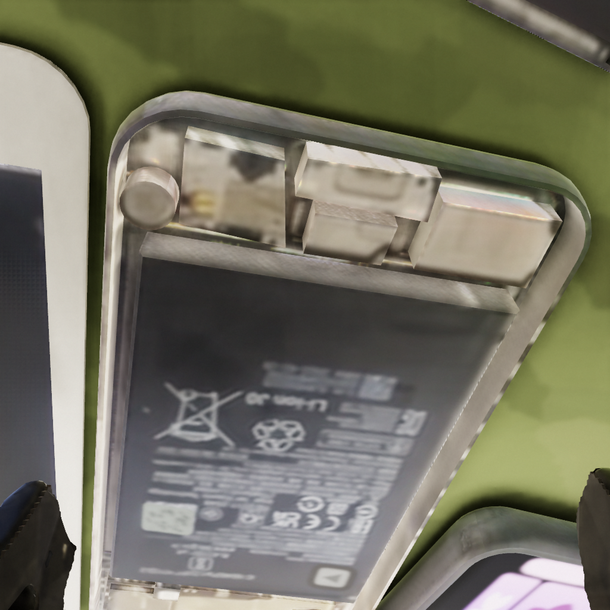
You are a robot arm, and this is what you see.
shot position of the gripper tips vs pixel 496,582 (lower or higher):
higher
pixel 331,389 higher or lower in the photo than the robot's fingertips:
higher
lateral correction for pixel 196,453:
left
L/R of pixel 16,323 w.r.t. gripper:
left
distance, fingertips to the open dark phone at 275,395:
2.1 centimeters
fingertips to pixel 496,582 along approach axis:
1.9 centimeters
